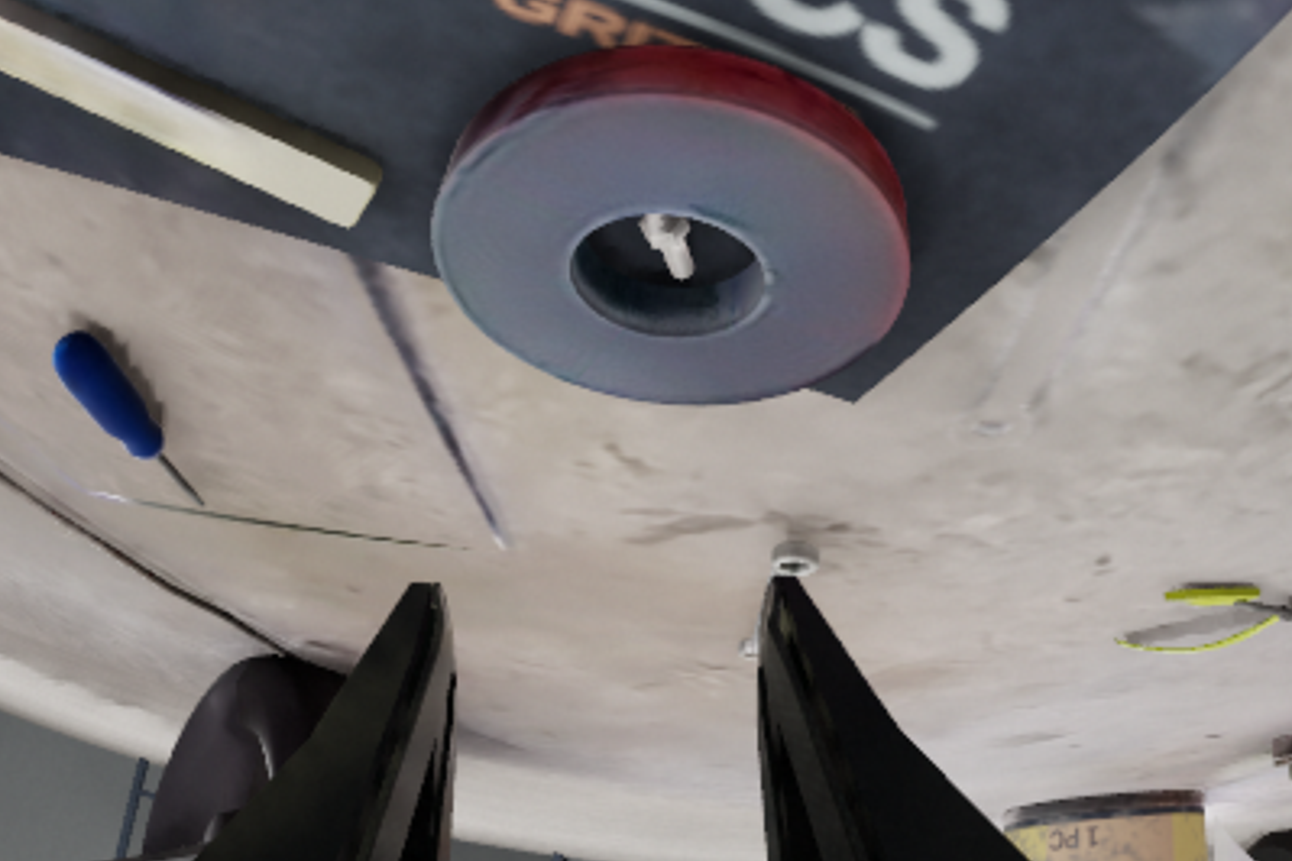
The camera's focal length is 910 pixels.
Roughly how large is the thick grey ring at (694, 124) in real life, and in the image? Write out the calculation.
Actual size ≈ 9.0 cm
Edges: (434, 208), (909, 240)
Size in pixels = sqrt((909 - 434)^2 + (240 - 208)^2) = 476 px
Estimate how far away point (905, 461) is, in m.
0.271
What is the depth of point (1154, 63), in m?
0.134
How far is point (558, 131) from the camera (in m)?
0.152
